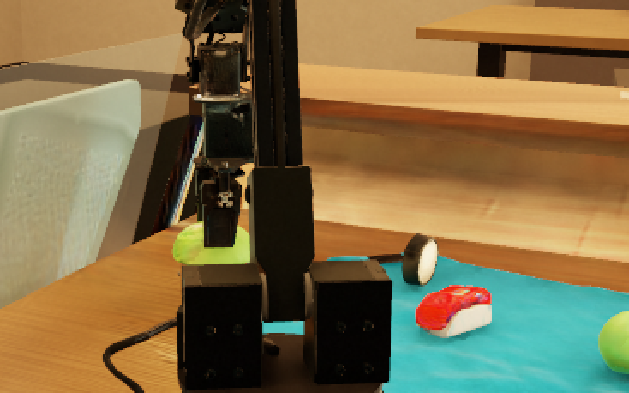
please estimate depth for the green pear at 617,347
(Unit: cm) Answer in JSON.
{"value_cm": 71.6}
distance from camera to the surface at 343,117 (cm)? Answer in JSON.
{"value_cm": 99.4}
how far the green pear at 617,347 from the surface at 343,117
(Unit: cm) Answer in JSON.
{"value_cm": 36.3}
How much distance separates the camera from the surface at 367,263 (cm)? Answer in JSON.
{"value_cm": 50.0}
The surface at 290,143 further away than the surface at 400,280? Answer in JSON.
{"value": false}
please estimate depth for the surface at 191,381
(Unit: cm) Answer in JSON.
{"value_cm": 47.3}
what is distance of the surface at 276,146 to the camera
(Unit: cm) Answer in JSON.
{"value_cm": 49.8}
